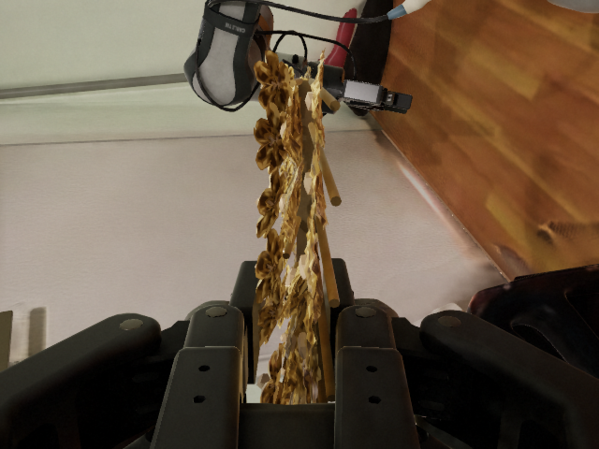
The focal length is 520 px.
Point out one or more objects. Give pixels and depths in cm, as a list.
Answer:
- ornate gold jewelry (306, 339): 11.6 cm

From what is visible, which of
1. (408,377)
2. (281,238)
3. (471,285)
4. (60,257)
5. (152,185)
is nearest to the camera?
(408,377)

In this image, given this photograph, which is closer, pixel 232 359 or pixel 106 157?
pixel 232 359

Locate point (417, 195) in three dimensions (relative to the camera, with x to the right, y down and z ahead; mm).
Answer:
(360, -87, 1577)

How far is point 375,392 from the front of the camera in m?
0.085

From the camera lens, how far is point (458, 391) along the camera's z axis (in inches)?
4.44

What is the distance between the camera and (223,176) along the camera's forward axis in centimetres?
152.5

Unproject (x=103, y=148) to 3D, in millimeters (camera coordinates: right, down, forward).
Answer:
(-589, -229, 1558)

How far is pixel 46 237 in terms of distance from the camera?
1232mm

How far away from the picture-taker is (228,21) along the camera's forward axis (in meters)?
0.634

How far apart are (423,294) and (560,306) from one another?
2.355ft

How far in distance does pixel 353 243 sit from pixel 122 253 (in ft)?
1.891

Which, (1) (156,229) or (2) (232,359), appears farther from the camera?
(1) (156,229)

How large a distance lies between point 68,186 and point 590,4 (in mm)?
1253

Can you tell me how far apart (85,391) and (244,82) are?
2.119 feet

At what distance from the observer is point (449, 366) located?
110 millimetres

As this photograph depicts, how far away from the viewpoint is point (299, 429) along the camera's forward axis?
3.37 inches

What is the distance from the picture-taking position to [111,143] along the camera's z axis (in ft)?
5.197
